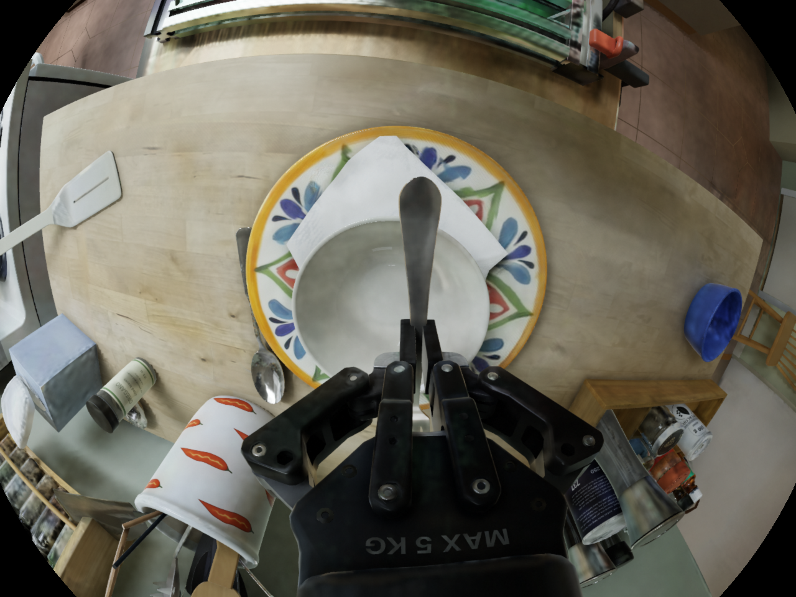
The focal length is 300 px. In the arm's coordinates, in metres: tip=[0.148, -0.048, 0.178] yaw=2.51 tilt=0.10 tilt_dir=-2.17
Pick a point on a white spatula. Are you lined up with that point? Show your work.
White spatula: at (90, 185)
Where the gripper would land: (410, 281)
Gap right in the image ≈ -0.388 m
Gap up in the image ≈ 0.130 m
Image right, in the arm's axes = (cos(yaw), sin(yaw)) = (cos(2.51), sin(2.51)) = (-0.807, 0.590)
Image up, in the arm's axes = (-sin(yaw), cos(yaw)) = (-0.590, -0.807)
Move = gap right * image right + gap up * image up = -0.388 * (-0.807, 0.590) + 0.130 * (-0.590, -0.807) = (0.236, -0.334) m
New position = tip + move = (0.148, -0.048) + (0.236, -0.334) = (0.384, -0.382) m
Length of the move = sqrt(0.236^2 + (-0.334)^2) = 0.409 m
Lined up (within 0.02 m)? 0.409 >= 0.02, so no
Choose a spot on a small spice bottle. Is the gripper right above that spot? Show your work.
Small spice bottle: at (129, 392)
Where the gripper would land: (410, 281)
Gap right in the image ≈ -0.346 m
Gap up in the image ≈ -0.124 m
Image right, in the arm's axes = (cos(yaw), sin(yaw)) = (cos(2.51), sin(2.51)) = (-0.807, 0.590)
Image up, in the arm's axes = (-sin(yaw), cos(yaw)) = (-0.590, -0.807)
Move = gap right * image right + gap up * image up = -0.346 * (-0.807, 0.590) + (-0.124) * (-0.590, -0.807) = (0.352, -0.104) m
New position = tip + move = (0.148, -0.048) + (0.352, -0.104) = (0.500, -0.152) m
Length of the move = sqrt(0.352^2 + (-0.104)^2) = 0.367 m
Lined up (within 0.02 m)? 0.367 >= 0.02, so no
